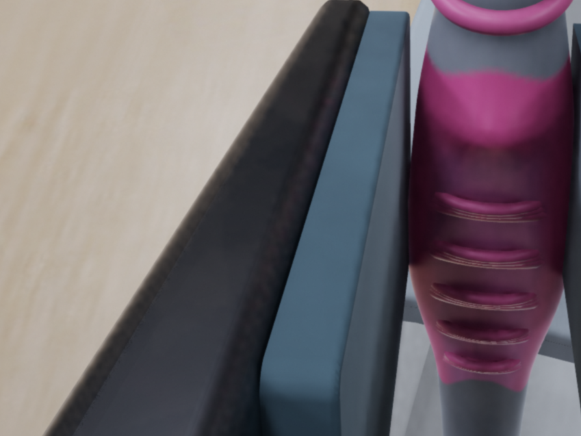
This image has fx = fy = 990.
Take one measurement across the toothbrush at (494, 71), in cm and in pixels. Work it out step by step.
True size ≈ 1.1 cm
Edges: (422, 67), (572, 77)
Size in pixels = √((572 − 422)² + (77 − 67)²) = 150 px
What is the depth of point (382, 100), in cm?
6.0
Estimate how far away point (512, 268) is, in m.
0.076
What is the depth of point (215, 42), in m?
0.304
